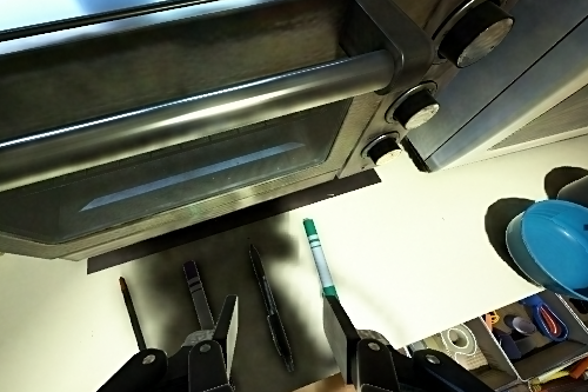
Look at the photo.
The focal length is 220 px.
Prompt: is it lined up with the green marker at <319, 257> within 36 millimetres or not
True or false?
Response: False

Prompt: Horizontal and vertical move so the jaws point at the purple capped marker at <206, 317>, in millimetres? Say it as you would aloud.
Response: Seventy-seven millimetres left, eighty-one millimetres down

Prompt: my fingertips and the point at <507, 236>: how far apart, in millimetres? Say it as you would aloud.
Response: Three hundred thirty-two millimetres

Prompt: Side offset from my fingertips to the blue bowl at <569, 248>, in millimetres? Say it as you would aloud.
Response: Three hundred eighty-one millimetres right

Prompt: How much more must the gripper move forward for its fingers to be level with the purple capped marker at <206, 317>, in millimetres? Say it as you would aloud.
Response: One hundred thirteen millimetres

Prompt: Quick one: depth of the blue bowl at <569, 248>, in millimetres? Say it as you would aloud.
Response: Two hundred seventy-nine millimetres

